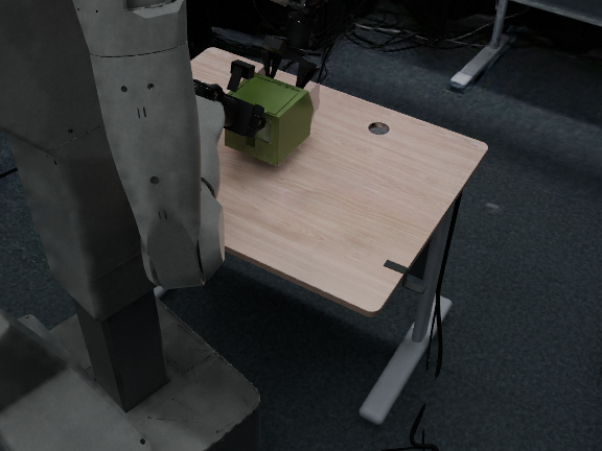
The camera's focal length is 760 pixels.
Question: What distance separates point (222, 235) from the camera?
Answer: about 1.07 meters

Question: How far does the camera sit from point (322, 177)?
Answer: about 1.67 meters

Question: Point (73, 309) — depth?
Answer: about 2.18 meters

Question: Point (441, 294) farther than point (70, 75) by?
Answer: about 1.19 meters

